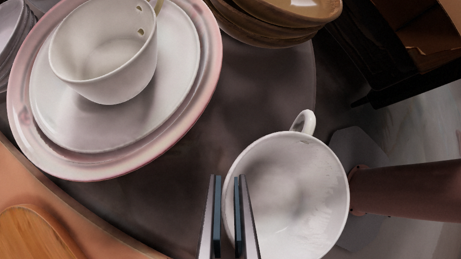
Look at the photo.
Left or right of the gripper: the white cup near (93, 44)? Looks like left.
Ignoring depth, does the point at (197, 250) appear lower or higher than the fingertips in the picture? In the picture, the point at (197, 250) appears lower than the fingertips.
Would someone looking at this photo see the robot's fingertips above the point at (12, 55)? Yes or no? No.
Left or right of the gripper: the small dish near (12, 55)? Looks like left.
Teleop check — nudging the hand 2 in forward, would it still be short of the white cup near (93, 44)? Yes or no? yes
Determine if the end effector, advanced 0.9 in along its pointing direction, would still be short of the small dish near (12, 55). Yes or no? yes
